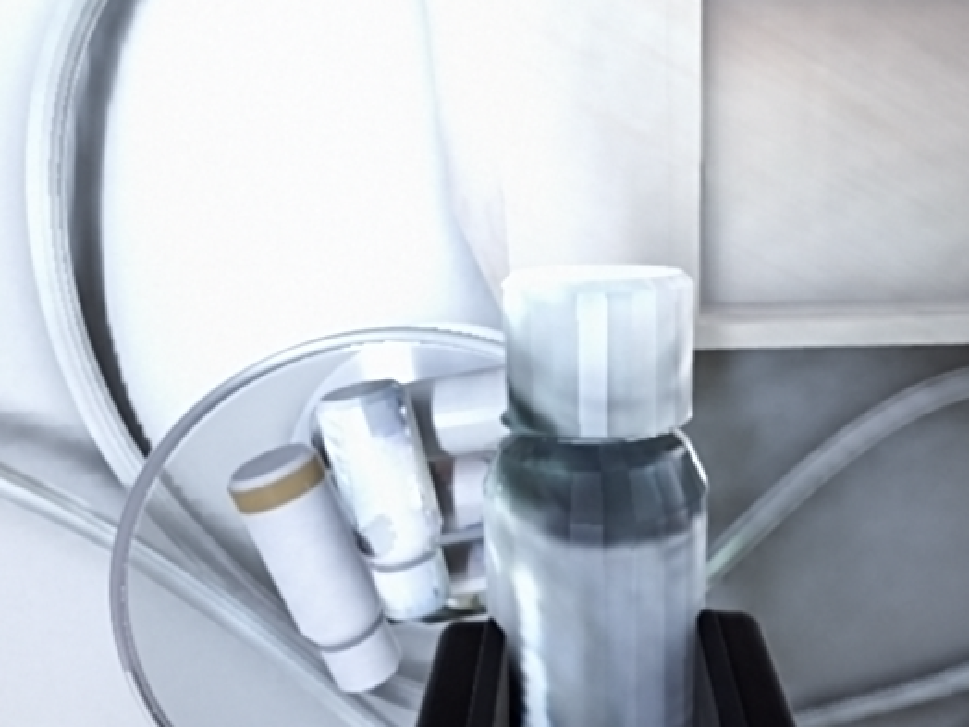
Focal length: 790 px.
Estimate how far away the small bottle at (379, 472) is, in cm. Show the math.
True size ≈ 5.9 cm
Opposite edges: (356, 383), (419, 617)
Size in the image = √((419 - 356)² + (617 - 383)²) = 242 px
Depth = focal length · true size / size in the image = 790 · 5.9 / 242 = 19.3 cm
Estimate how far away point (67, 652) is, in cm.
23.4
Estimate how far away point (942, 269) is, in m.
0.205
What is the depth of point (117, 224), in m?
0.206
